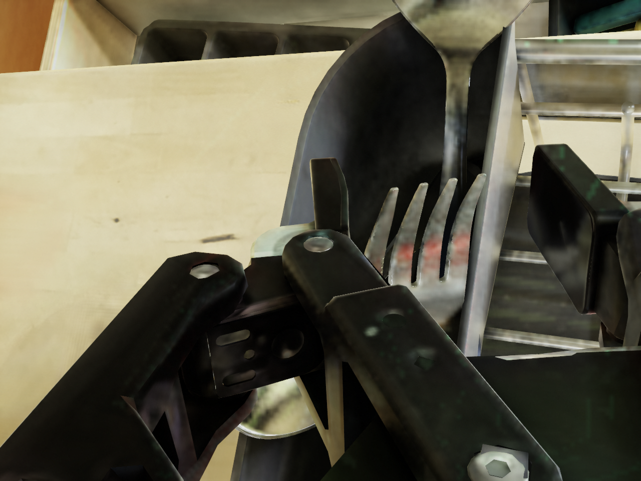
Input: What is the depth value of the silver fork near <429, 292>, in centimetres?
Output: 18.4 cm
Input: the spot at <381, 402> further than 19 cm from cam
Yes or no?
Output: no
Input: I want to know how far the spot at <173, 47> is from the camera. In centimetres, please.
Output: 66.9 cm
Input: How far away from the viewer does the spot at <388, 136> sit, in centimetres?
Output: 24.7 cm
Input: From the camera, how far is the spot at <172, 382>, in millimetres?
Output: 102 mm
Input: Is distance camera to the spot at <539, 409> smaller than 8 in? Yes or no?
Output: yes
